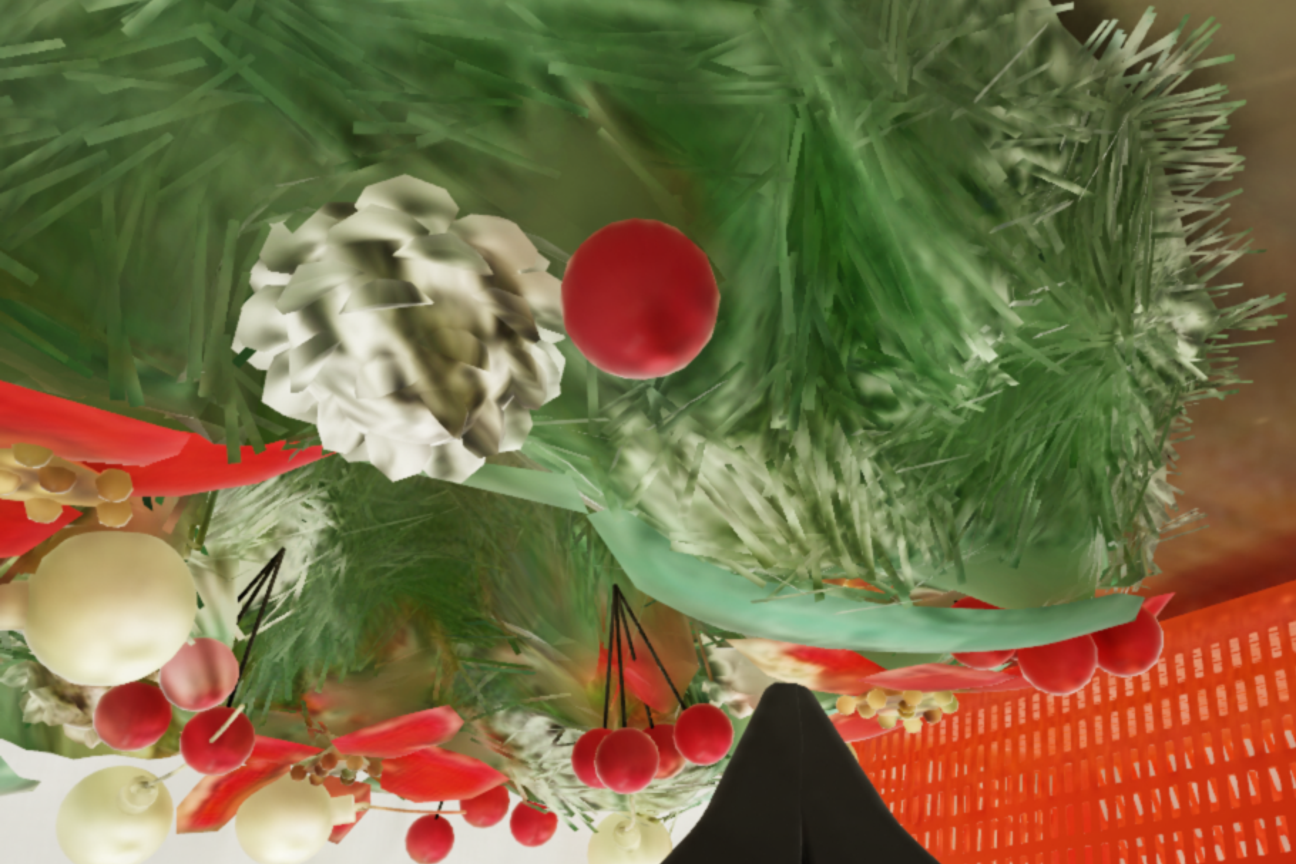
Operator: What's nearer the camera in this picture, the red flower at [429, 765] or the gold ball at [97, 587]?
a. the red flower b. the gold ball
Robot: b
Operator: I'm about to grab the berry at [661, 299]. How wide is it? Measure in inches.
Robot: 0.7 inches
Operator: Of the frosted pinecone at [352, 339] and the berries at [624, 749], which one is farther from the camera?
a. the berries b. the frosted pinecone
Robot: a
